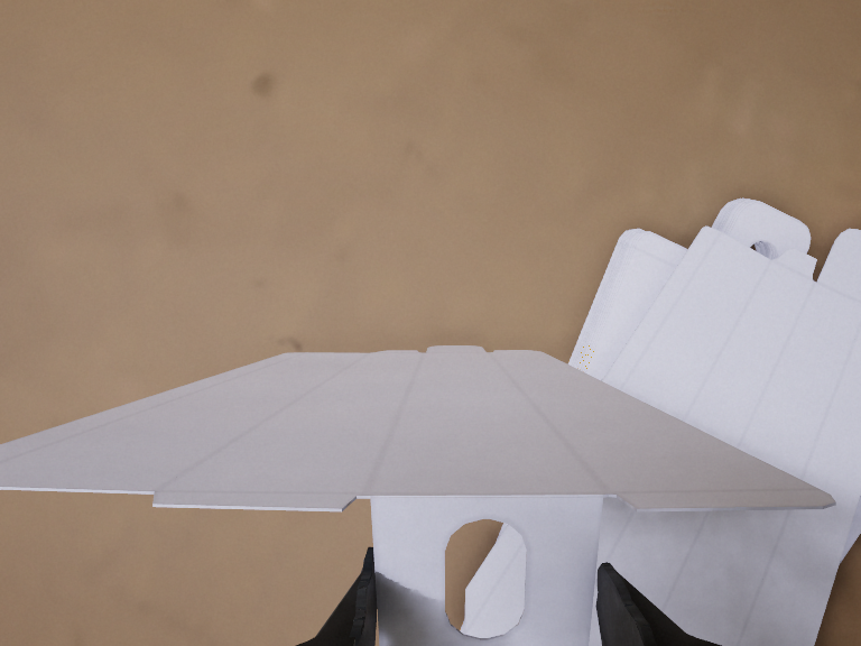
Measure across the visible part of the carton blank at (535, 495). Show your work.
True size: about 9.6 cm
Opposite edges: (153, 495), (831, 495)
Apparent size = 831 - 153 = 678 px
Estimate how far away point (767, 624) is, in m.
0.35
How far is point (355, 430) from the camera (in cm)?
17.7
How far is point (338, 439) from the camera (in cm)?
16.9
